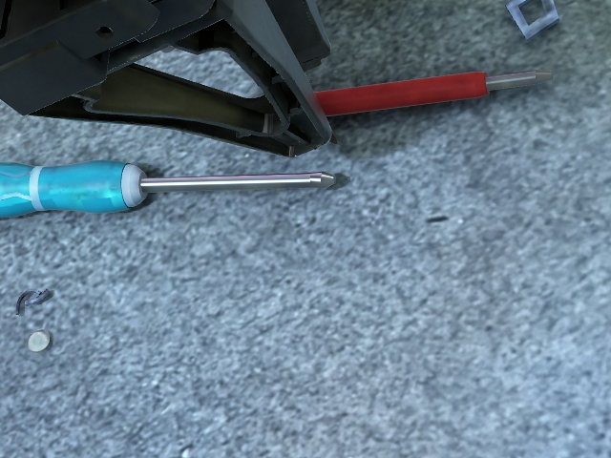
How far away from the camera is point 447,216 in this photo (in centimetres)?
54.9

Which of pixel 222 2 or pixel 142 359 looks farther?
pixel 142 359

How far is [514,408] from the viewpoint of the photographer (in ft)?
1.695

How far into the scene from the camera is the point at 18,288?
57.6 centimetres

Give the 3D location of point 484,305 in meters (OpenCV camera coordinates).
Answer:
(0.042, 0.018, 0.533)

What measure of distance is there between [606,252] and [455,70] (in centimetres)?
6.9

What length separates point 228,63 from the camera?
1.947ft

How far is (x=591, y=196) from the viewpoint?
1.770 ft

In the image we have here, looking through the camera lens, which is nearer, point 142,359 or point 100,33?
point 100,33

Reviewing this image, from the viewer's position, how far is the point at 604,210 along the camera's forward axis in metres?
0.536

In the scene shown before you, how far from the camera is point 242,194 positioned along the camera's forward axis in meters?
0.570

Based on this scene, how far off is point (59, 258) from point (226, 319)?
0.172 ft

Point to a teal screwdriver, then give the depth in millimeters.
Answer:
(33, 193), 577 millimeters

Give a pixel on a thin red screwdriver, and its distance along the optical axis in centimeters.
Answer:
[430,93], 56.2 centimeters

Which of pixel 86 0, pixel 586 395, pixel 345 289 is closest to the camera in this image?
pixel 86 0

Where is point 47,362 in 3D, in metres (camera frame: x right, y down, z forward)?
(-0.065, 0.033, 0.562)

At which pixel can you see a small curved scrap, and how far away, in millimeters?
(33, 301), 570 millimeters

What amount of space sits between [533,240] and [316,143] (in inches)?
2.24

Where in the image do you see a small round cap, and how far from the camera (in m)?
[40,340], 0.563 m

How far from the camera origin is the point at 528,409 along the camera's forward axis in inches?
20.30
